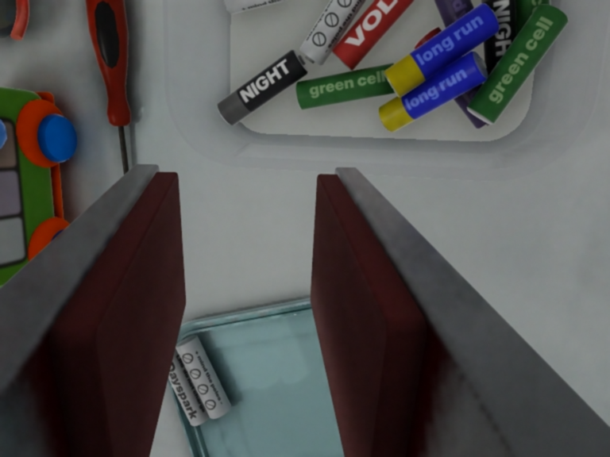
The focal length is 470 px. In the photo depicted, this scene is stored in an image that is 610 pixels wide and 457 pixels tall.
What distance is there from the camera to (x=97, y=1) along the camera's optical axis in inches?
9.52

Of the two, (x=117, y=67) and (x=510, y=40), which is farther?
(x=117, y=67)

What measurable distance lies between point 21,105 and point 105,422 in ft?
0.87

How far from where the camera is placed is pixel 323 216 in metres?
0.07

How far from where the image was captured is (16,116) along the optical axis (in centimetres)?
24.5

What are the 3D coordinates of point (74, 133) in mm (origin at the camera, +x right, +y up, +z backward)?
(-138, 57, -278)

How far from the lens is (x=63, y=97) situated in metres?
0.28

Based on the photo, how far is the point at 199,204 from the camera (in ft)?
0.88

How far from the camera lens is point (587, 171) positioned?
0.22 m

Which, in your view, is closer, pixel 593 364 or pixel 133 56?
pixel 593 364

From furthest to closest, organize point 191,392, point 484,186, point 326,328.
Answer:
point 191,392 → point 484,186 → point 326,328

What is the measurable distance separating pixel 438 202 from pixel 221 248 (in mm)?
124

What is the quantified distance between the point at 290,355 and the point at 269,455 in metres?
0.07

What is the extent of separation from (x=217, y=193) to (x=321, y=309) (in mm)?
207

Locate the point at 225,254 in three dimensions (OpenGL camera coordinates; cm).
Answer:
(-4.6, -1.5, -27.1)

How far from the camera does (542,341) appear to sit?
23.7 centimetres

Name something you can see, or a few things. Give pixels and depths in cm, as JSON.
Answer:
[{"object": "blue battery", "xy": [428, 60], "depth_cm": 19.9}, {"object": "white battery", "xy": [212, 390], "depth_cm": 27.3}, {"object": "green battery", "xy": [520, 48], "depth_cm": 19.1}, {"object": "red battery", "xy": [382, 21], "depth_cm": 21.4}, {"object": "red screwdriver", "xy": [113, 13], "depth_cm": 24.5}]

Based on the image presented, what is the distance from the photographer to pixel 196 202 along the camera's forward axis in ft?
0.89
